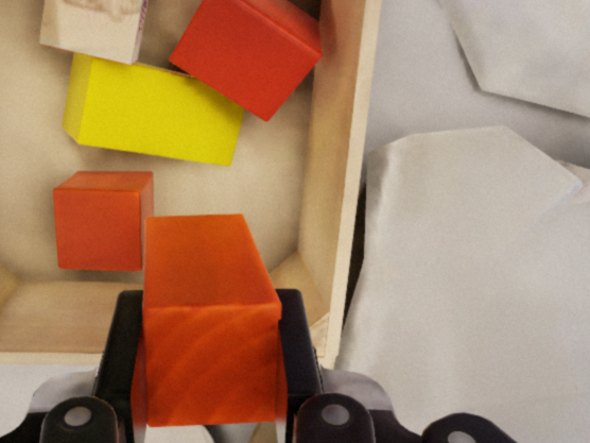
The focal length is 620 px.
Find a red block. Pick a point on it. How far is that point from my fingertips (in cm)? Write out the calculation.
Where the fingertips would meet: pixel (210, 319), depth ≈ 14.6 cm
Red block: pixel (209, 328), depth ≈ 12.7 cm
Ahead = object depth - fingertip depth = 12.7 - 14.6 = -1.9 cm
Right of the fingertips ≈ 0.0 cm
Down from the fingertips ≈ -0.1 cm
Straight-line distance = sqrt(ahead^2 + right^2 + down^2) = sqrt((-1.9)^2 + 0.0^2 + (-0.1)^2) = 1.9 cm
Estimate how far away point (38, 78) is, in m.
0.23
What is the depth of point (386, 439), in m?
0.10
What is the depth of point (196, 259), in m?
0.15
